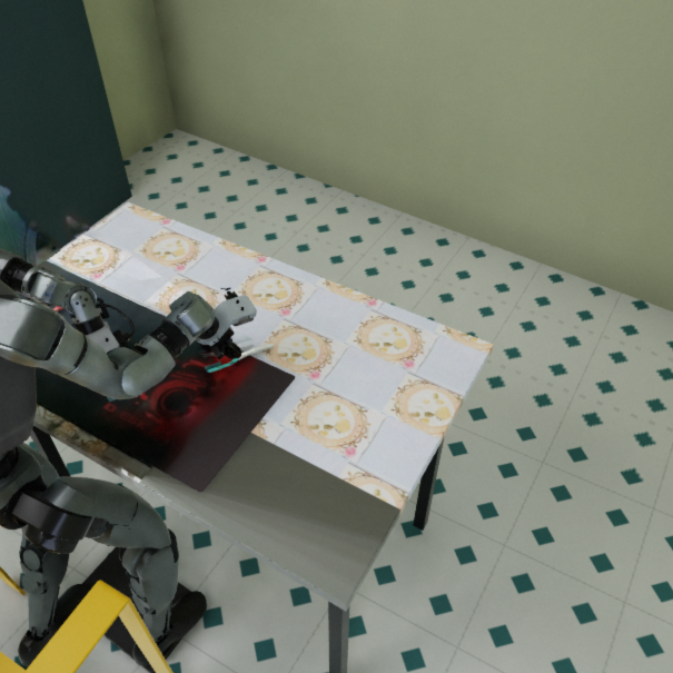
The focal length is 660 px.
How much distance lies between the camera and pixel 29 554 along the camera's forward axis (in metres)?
1.465

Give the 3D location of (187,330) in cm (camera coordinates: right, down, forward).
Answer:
(-23.9, -1.0, 105.8)

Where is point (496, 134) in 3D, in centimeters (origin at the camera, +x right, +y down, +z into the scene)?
(57.7, -73.1, 237.1)

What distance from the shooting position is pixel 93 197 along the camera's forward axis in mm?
2726

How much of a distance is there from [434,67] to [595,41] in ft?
1.845

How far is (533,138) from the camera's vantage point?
2304 millimetres

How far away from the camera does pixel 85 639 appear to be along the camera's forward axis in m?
1.057

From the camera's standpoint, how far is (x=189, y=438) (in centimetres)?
119.2

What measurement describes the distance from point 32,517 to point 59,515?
43 mm

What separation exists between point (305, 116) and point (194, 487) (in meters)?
2.080

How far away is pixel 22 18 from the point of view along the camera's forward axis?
2.140 meters

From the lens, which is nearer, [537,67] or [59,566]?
[59,566]

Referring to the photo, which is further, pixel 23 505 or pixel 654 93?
pixel 654 93

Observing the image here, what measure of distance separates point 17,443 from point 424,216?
207.9 centimetres

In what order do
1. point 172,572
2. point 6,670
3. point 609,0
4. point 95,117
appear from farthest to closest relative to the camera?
point 95,117
point 609,0
point 172,572
point 6,670

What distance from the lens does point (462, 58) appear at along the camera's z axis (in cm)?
226.2

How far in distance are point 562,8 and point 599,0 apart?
108mm

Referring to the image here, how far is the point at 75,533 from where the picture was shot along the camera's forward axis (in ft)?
3.636

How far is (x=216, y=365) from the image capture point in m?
1.301

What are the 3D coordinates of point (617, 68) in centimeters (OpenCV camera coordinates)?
(86.0, -82.0, 200.8)

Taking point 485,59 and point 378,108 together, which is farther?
point 378,108

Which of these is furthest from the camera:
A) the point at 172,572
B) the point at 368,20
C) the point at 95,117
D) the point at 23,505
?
the point at 95,117

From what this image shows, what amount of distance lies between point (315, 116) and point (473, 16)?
0.844m
